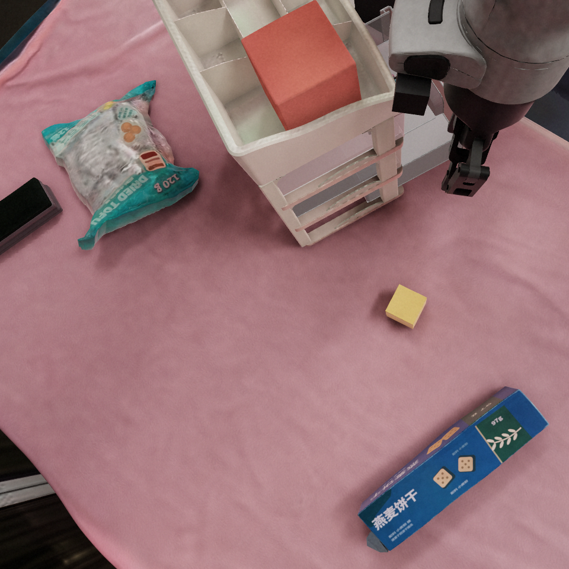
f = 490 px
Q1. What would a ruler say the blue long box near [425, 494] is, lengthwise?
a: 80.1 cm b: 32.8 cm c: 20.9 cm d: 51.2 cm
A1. c: 20.9 cm

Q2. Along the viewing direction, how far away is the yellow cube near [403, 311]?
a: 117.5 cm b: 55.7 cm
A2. b: 55.7 cm

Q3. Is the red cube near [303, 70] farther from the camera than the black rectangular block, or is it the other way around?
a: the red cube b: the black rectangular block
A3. b: the black rectangular block

